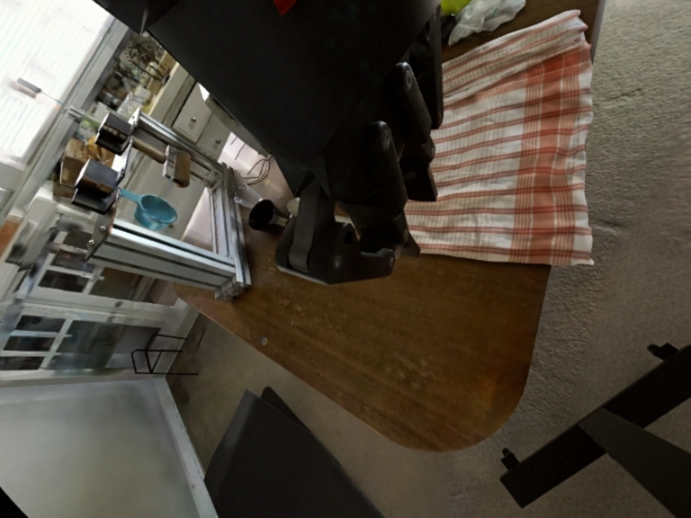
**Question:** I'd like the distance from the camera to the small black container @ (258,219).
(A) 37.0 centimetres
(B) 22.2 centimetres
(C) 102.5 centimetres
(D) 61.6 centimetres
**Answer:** (D) 61.6 centimetres

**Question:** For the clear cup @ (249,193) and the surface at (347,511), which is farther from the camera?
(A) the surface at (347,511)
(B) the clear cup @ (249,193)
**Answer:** (A) the surface at (347,511)

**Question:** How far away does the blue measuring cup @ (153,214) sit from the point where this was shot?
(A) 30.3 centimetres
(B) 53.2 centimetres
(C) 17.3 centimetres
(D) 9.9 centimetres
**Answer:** (B) 53.2 centimetres

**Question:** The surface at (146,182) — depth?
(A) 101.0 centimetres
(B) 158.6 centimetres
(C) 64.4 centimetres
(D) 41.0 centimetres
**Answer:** (B) 158.6 centimetres

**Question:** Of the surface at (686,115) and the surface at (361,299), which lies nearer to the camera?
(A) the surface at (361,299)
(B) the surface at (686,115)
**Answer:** (A) the surface at (361,299)

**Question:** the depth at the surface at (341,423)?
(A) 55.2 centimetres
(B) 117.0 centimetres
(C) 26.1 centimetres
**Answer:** (B) 117.0 centimetres

